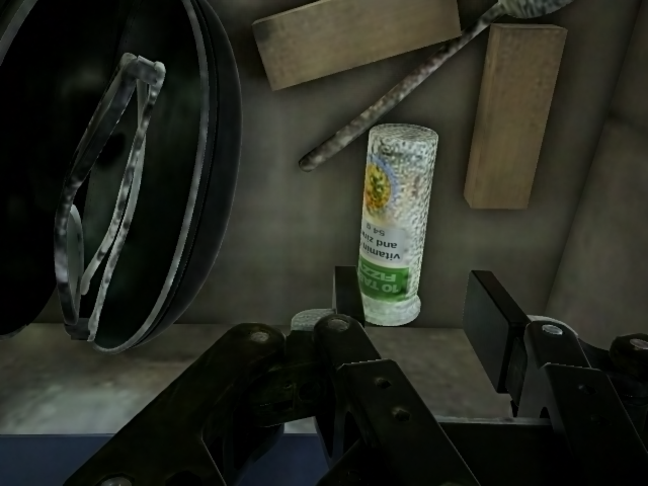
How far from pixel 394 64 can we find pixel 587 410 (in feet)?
0.537

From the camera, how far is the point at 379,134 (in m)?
0.214

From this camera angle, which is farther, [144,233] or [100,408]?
[144,233]

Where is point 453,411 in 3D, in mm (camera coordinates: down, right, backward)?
(76, 58, -234)

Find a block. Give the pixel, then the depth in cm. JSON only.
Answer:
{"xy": [506, 78], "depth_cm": 20.4}

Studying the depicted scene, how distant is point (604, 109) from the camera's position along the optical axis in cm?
22.7

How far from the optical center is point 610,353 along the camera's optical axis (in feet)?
0.403

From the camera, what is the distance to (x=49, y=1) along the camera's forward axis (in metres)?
0.188

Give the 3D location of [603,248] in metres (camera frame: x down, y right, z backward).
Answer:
(0.002, 0.123, -0.229)

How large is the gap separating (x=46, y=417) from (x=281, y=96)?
0.554 ft

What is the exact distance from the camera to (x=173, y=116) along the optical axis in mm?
222

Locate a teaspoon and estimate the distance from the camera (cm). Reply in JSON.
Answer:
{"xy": [514, 7], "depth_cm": 20.2}

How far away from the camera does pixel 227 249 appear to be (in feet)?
0.844

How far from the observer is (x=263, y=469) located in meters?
0.154

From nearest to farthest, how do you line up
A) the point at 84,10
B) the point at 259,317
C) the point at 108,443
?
1. the point at 108,443
2. the point at 84,10
3. the point at 259,317

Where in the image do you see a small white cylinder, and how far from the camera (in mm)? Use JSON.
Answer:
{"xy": [391, 228], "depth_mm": 219}

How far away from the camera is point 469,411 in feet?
0.768

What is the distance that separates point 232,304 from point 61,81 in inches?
5.11

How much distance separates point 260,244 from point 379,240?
64mm

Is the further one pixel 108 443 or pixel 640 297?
pixel 640 297

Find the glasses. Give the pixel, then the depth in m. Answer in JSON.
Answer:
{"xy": [153, 73], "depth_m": 0.175}
